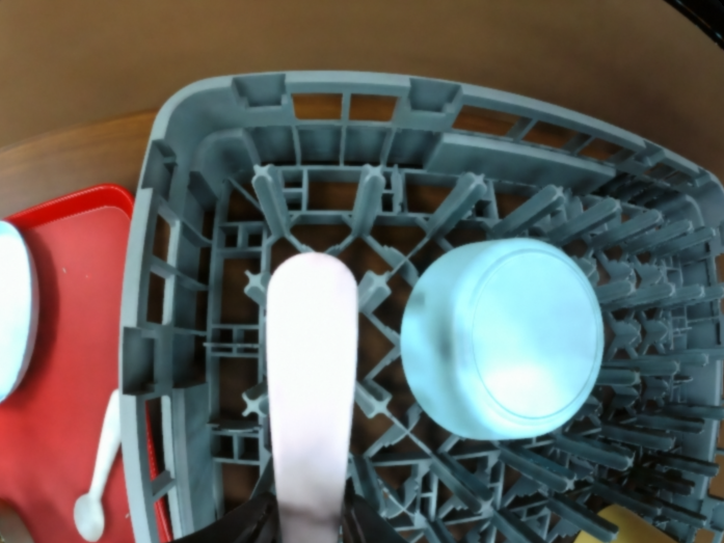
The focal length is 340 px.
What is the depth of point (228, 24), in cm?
18.0
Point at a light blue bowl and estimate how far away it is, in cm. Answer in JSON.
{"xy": [510, 331], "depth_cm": 13.5}
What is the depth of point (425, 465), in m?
0.20
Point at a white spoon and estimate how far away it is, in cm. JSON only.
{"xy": [84, 511], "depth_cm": 19.6}
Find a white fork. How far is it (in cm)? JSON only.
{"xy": [306, 446], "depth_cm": 7.1}
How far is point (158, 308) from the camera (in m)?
0.23
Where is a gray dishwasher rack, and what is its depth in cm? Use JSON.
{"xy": [220, 155], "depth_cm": 20.5}
